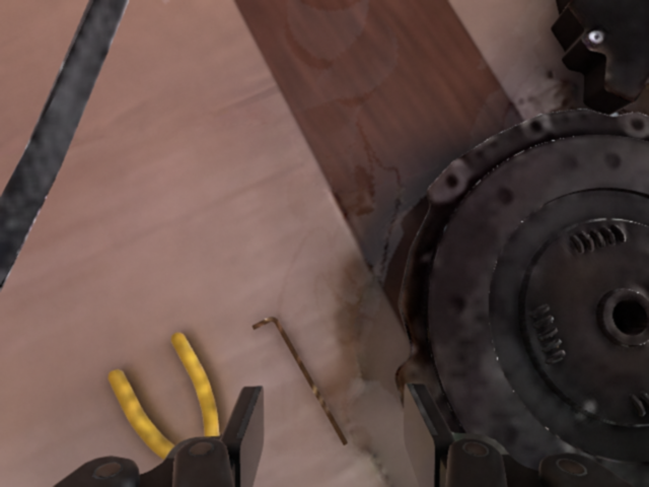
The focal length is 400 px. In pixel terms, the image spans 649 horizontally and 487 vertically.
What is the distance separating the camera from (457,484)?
0.079 meters

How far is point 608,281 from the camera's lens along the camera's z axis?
8.77 inches

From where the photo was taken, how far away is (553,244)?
227mm

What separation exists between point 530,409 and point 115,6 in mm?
245

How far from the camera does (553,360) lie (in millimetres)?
211

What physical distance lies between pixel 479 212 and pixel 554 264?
5.0 cm

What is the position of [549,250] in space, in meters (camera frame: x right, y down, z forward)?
(0.128, 0.004, 0.226)

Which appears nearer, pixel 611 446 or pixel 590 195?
pixel 611 446

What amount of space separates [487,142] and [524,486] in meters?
0.201

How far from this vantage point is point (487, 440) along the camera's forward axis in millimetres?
104

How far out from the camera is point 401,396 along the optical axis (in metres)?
0.213

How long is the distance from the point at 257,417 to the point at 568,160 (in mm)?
228

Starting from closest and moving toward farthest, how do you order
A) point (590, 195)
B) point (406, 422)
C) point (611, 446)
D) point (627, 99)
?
point (406, 422)
point (611, 446)
point (590, 195)
point (627, 99)

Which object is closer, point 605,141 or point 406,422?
point 406,422

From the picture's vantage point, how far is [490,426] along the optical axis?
20.9cm

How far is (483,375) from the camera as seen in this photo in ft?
0.700

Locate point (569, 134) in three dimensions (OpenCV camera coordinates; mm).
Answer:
(151, -67, 244)
